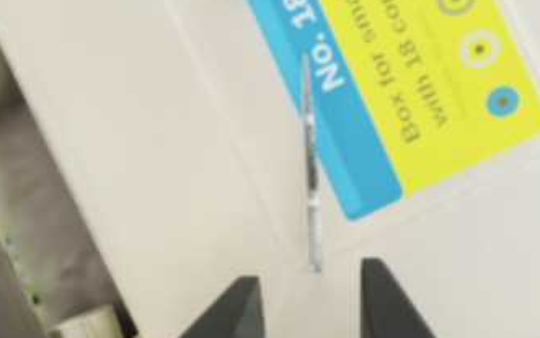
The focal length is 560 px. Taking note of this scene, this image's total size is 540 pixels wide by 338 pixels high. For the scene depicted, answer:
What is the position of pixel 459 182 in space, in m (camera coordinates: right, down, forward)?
(0.042, 0.003, 0.119)

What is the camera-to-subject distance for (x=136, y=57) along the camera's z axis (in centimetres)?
13.4

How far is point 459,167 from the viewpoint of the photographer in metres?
0.119

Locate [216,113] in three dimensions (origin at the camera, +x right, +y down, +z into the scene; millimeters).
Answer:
(-11, -13, 129)

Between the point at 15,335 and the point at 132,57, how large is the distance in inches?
4.04

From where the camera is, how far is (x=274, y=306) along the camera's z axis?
128mm

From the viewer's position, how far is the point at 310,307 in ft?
0.416

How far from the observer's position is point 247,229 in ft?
0.423

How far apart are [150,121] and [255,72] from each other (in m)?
0.027

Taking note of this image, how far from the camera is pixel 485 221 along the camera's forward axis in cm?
11.8

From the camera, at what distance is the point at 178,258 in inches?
5.27

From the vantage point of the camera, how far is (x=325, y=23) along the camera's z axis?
0.408 ft

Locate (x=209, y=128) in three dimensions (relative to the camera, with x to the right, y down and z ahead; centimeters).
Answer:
(-1.3, -0.9, 13.0)

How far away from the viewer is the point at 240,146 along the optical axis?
129 millimetres

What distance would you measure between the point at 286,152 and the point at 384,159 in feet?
0.073
